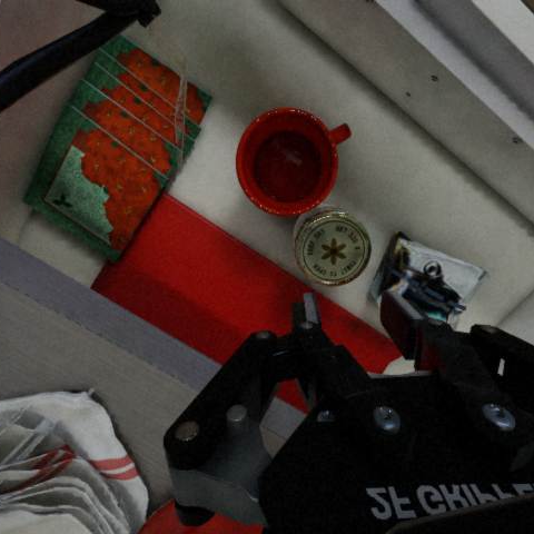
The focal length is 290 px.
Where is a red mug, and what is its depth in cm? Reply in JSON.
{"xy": [272, 166], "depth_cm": 32.9}
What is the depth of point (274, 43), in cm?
29.7
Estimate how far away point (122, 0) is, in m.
0.083
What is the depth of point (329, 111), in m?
0.315
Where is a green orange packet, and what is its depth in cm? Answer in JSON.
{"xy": [136, 148], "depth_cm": 31.5}
